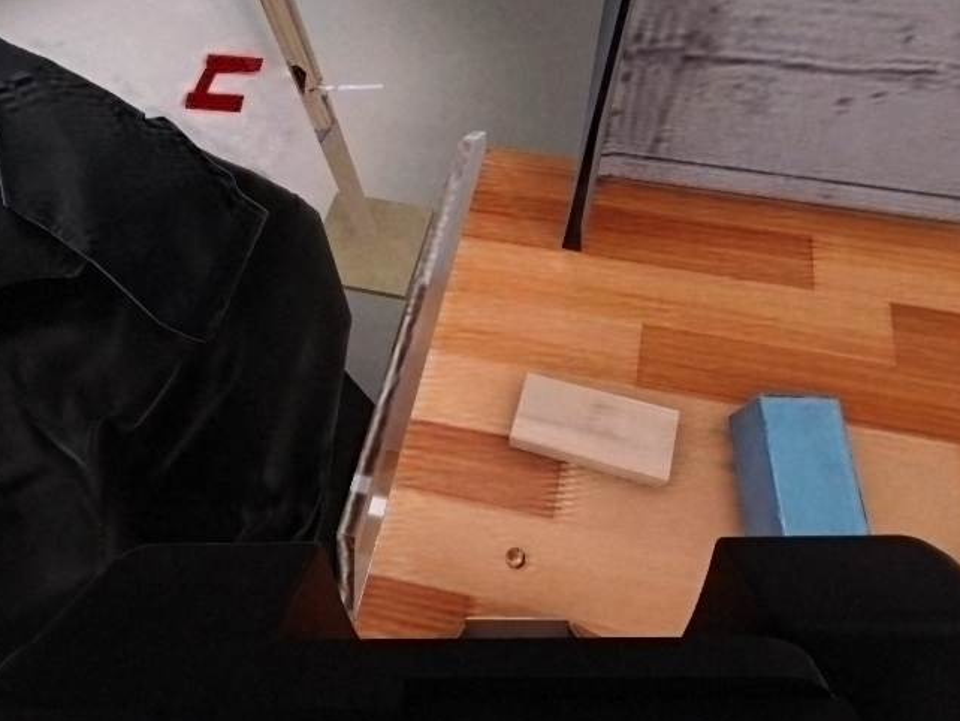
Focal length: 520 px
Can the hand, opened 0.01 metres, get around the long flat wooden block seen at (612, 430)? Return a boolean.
False
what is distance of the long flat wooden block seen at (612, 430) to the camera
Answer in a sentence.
The depth of the long flat wooden block seen at (612, 430) is 0.194 metres.
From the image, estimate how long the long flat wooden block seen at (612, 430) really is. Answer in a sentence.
Based on the photo, the length of the long flat wooden block seen at (612, 430) is estimated at 0.059 metres.
